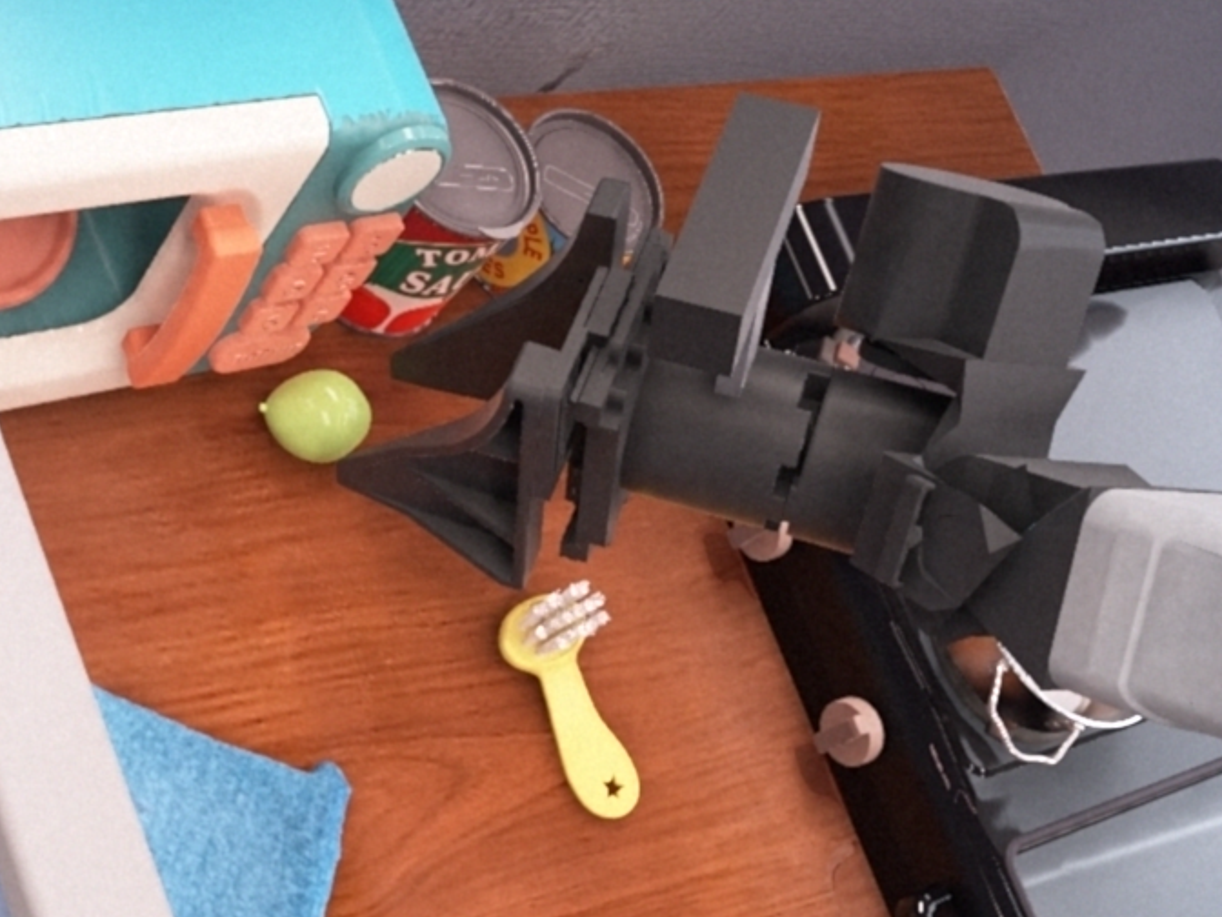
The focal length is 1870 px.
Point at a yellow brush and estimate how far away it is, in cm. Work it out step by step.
Position in the image: (535, 624)
Opposite edges: (547, 595), (590, 811)
Size in pixels = √((590 - 547)² + (811 - 595)²) = 220 px
Actual size ≈ 8.4 cm
Distance = focal length · actual size / size in pixels = 1870 · 8.4 / 220 = 71.4 cm
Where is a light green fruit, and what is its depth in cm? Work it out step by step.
Position in the image: (320, 413)
Opposite edges: (285, 382), (352, 449)
Size in pixels = √((352 - 285)² + (449 - 382)²) = 95 px
Actual size ≈ 3.5 cm
Distance = focal length · actual size / size in pixels = 1870 · 3.5 / 95 = 68.9 cm
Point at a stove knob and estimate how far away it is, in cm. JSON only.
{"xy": [859, 739], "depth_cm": 74.4}
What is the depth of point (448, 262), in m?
0.699
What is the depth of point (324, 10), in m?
0.582
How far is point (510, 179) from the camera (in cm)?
70.4
